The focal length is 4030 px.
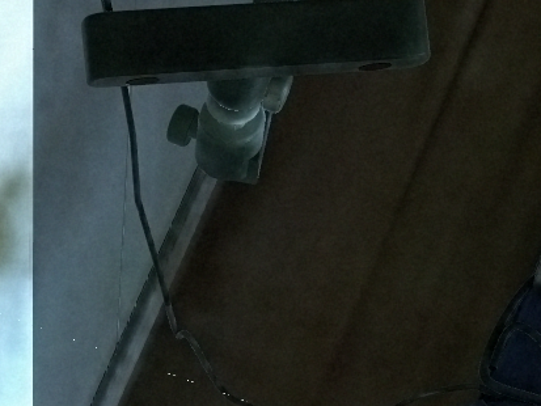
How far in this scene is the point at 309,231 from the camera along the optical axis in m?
3.413

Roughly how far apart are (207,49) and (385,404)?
1.359m

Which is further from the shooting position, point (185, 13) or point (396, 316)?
point (396, 316)

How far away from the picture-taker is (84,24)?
1996mm

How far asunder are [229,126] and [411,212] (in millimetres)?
1339

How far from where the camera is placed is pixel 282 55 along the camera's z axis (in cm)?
200.5

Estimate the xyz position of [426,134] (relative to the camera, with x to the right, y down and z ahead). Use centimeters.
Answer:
(13.4, -5.9, 347.2)

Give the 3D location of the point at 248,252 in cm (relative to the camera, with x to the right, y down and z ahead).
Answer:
(-1.9, 4.1, 339.8)

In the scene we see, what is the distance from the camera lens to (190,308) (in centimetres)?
336.5

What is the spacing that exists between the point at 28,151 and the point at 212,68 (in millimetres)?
110

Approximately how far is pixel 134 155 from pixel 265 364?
3.792ft

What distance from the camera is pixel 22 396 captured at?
2.137 m

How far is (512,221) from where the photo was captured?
3430mm

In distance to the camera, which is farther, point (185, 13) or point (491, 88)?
point (491, 88)

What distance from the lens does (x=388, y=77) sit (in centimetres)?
350.0

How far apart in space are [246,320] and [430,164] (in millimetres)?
224

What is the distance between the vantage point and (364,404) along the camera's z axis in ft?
10.916

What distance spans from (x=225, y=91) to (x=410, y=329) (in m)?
1.331

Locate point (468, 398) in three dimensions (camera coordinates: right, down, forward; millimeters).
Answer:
(164, 162, 3336)

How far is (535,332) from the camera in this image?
2.543m
